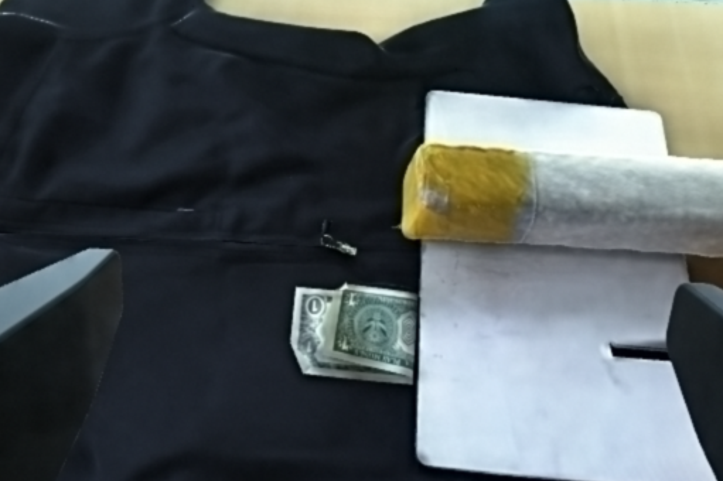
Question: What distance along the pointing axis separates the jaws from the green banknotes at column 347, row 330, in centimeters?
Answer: 36.3cm more.

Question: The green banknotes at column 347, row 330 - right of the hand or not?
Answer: no

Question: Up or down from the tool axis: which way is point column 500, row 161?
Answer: It's down in the gripper's frame.

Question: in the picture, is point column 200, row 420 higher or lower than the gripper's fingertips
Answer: Point column 200, row 420 is lower in the picture.

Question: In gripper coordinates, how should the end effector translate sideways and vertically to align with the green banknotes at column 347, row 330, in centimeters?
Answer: Go 1.2cm to the left and 24.3cm down.

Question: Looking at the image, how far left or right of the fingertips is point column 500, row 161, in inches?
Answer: I'd say 3.7in to the right.

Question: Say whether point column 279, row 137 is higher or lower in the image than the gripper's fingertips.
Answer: In the image, point column 279, row 137 appears higher than the gripper's fingertips.

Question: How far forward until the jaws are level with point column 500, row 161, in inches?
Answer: Around 16.4in forward.

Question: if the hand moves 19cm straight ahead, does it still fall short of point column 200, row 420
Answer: yes

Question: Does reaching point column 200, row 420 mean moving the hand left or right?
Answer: Left for point column 200, row 420.

